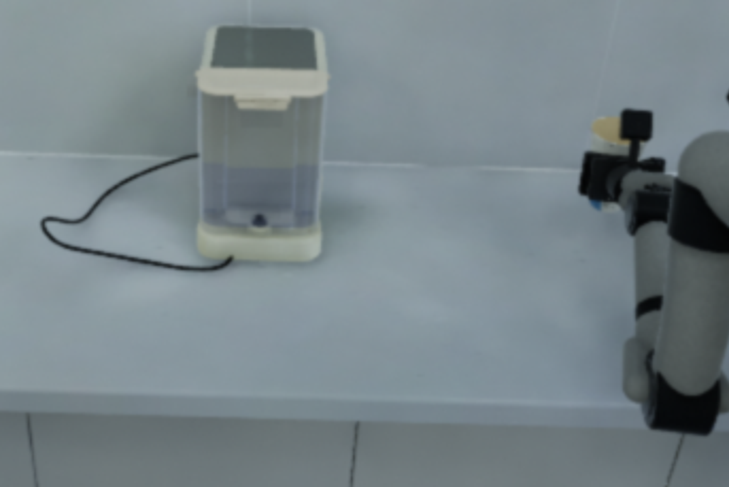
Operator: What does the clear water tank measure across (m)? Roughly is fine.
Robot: About 0.2 m.
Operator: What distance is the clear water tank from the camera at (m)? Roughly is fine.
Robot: About 1.4 m.
